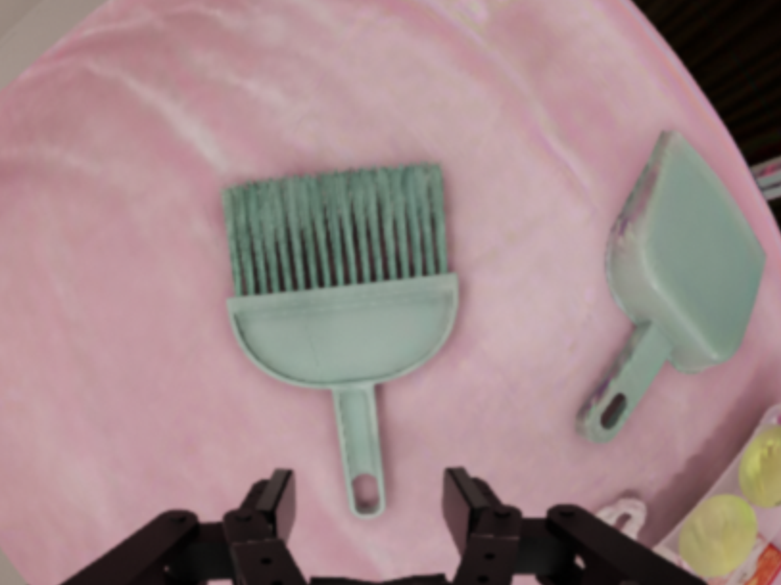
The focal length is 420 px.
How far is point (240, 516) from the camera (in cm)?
9.6
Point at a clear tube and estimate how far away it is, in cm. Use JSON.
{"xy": [743, 497], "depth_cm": 15.9}
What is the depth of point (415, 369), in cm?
21.0
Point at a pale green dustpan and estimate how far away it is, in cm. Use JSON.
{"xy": [682, 280], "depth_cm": 19.8}
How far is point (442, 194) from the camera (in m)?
0.221
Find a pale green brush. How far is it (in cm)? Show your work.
Location: (361, 353)
Opposite edges: (245, 353), (449, 334)
Apparent size = sqrt((449 - 245)**2 + (353 - 334)**2) = 205 px
Actual size ~ 10.8 cm
Depth = focal length * actual size / apparent size = 420 * 10.8 / 205 = 22.1 cm
